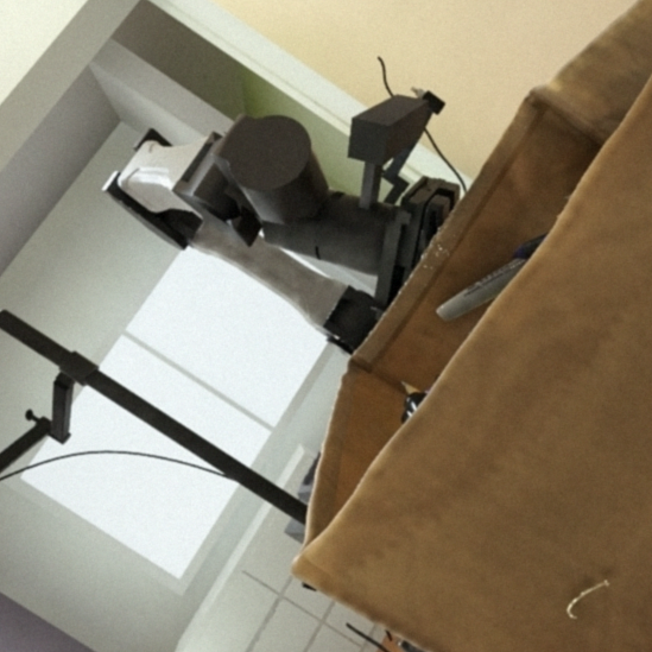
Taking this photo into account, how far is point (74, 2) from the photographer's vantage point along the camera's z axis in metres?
1.544

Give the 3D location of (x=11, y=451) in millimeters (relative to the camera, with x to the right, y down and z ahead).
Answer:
(-529, 213, 925)

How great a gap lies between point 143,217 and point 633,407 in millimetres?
611

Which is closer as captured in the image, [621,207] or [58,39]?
[621,207]

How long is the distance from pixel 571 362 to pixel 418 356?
23.9 cm

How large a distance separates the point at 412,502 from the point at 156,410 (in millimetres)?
790

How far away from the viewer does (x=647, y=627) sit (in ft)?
0.447

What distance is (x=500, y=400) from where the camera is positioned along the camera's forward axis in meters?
0.125

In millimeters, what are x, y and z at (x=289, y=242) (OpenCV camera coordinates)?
(-28, -65, 432)

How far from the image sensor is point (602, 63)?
0.764ft

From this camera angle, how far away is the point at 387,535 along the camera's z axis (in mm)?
135

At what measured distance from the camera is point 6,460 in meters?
0.909

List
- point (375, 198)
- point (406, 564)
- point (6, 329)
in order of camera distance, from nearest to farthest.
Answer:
point (406, 564) < point (375, 198) < point (6, 329)

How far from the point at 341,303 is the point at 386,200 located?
1.824 ft

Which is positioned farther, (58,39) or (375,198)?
(58,39)

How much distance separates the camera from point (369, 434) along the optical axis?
0.261 metres

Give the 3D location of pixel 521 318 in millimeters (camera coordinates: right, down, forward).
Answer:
(44, -2, 121)

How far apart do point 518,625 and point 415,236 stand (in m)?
0.277

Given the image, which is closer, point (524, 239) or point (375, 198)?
point (524, 239)

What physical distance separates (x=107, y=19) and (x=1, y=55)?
336 mm

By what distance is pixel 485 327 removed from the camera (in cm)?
12.3

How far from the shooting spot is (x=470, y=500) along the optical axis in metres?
0.131

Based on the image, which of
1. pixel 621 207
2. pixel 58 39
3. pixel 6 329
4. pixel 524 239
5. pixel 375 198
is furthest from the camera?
pixel 58 39
